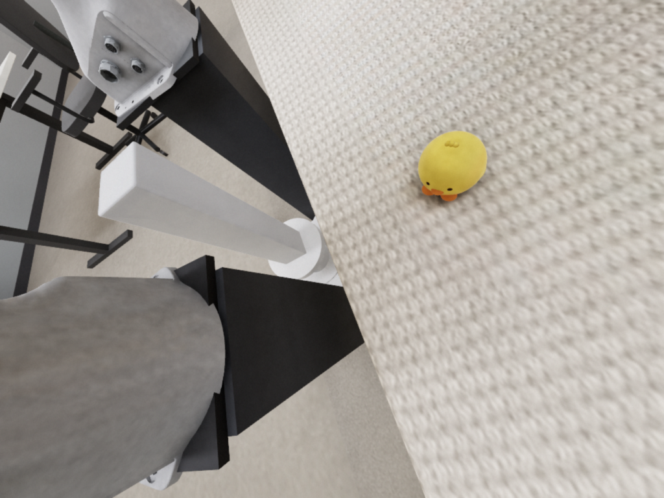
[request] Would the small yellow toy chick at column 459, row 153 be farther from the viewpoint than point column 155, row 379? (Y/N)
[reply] N
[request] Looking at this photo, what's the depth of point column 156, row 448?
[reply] ~146 mm
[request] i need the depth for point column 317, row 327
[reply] ~335 mm
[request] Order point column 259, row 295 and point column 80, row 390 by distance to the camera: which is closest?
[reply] point column 80, row 390
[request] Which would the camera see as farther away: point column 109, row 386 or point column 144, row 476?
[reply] point column 144, row 476
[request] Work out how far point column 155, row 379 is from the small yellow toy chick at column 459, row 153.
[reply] ~232 mm
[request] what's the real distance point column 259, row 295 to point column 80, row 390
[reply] ~141 mm
